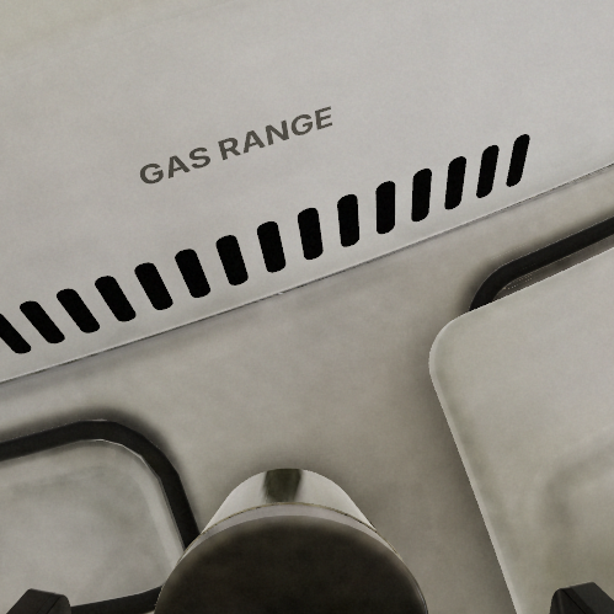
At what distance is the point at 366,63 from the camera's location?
0.376ft

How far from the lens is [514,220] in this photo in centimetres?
19.7

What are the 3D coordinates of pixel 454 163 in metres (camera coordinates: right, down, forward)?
(0.040, -0.038, 0.150)

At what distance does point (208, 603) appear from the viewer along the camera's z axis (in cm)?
8.5

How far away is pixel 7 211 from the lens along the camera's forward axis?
113 mm

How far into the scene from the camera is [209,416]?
0.18 m

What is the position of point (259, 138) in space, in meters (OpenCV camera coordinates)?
(-0.010, -0.036, 0.121)

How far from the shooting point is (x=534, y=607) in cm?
13.4

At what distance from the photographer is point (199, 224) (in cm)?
13.6

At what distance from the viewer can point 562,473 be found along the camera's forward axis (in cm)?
14.2

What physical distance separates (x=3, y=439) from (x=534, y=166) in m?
0.20

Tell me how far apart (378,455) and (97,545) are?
107 mm

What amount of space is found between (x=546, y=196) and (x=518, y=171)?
45 mm

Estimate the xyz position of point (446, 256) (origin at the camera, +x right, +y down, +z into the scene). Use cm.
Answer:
(4.7, -1.6, 19.3)

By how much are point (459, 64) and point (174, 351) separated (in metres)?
0.12

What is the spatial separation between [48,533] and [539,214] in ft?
0.70

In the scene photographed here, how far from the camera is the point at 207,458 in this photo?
0.584 ft
